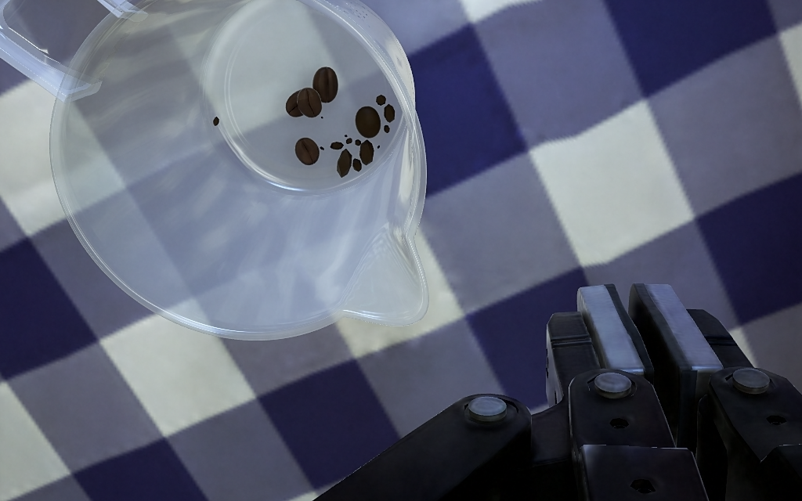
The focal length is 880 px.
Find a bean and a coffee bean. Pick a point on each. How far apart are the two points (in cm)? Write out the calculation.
Bean: pixel (366, 123), depth ≈ 26.5 cm
Coffee bean: pixel (323, 79), depth ≈ 26.0 cm
Gap in the image plane ≈ 1.7 cm
Depth gap = 26.5 - 26.0 = 0.5 cm
Straight-line distance = √(gap in the image plane² + depth gap²) = √(1.7² + 0.5²) = 1.8 cm
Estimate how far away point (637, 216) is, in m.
0.279
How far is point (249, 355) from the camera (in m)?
0.307
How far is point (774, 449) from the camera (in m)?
0.099
